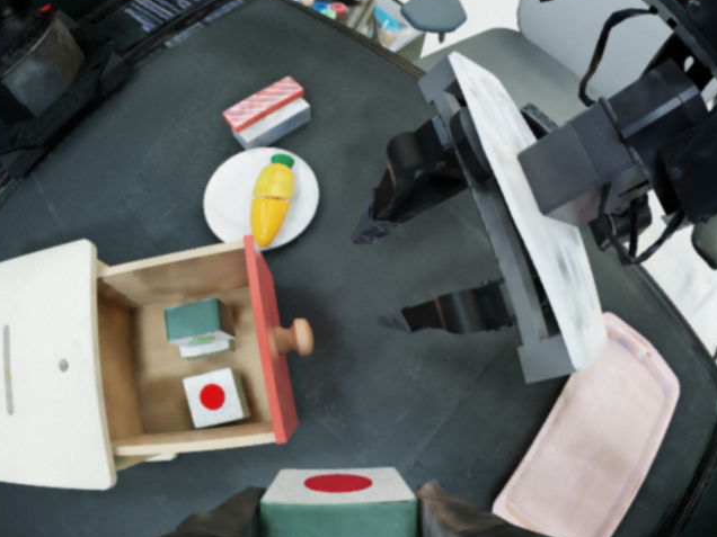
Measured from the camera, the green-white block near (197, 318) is 21.5 cm away.
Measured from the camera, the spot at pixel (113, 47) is 32.7 cm away.
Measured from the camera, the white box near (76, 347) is 17.1 cm away.
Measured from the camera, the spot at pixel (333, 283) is 30.7 cm away.
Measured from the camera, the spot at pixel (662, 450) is 28.1 cm away.
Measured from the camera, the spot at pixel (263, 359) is 18.9 cm away.
